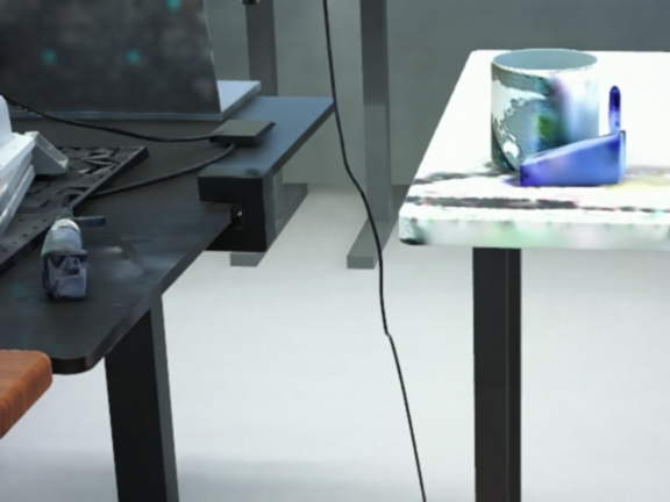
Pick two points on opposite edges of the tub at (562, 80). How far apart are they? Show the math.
Real size ≈ 10.8 cm
Edge pixels: (490, 110), (599, 110)
Size in pixels = 599 - 490 = 109 px
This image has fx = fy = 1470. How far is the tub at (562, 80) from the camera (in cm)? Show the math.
Depth = focal length * real size / size in pixels = 1470 * 10.8 / 109 = 145.7 cm
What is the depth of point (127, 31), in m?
1.952
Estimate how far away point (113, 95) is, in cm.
200.9
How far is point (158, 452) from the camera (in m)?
2.243
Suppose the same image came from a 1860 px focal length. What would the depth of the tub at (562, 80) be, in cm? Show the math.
Depth = focal length * real size / size in pixels = 1860 * 10.8 / 109 = 184.3 cm
